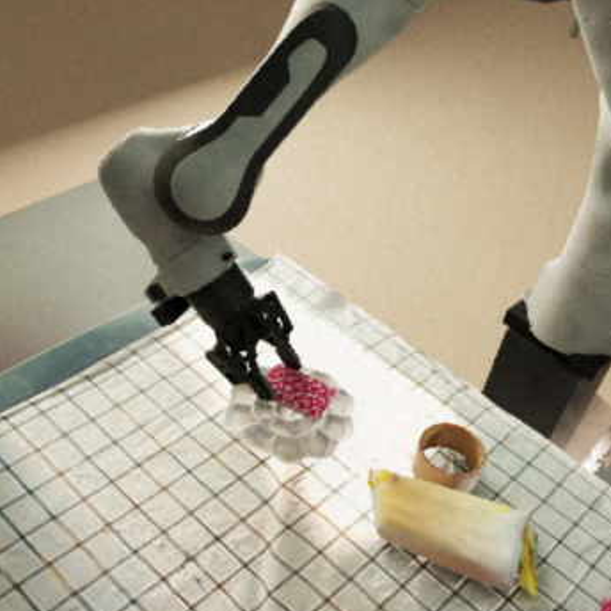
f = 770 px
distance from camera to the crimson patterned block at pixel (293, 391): 991 mm.
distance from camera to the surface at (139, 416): 1004 mm.
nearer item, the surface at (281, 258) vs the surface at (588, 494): The surface at (588, 494).
